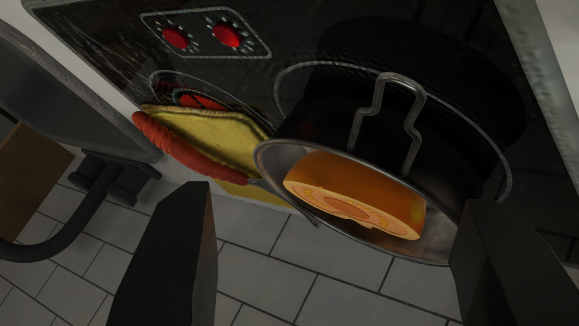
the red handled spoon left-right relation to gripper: left
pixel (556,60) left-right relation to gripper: right
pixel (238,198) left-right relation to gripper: left
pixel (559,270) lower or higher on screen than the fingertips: lower
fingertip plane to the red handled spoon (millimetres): 161
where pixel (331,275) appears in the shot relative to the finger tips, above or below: below
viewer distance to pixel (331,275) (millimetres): 382
